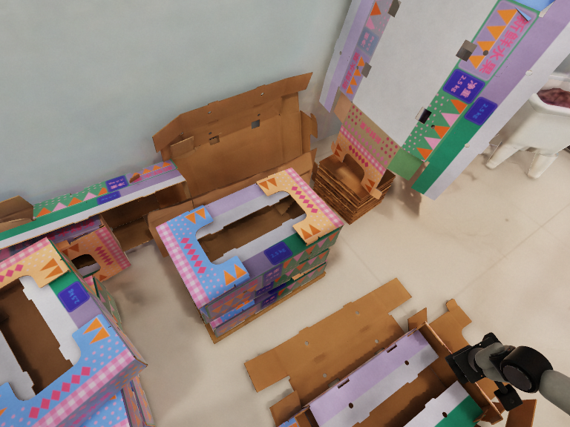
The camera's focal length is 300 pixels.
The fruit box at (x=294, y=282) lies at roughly 91.8 cm from the camera.
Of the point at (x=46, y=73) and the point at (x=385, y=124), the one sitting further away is the point at (x=385, y=124).
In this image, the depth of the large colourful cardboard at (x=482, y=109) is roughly 74.4 cm.
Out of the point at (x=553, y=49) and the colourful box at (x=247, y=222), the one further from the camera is the colourful box at (x=247, y=222).
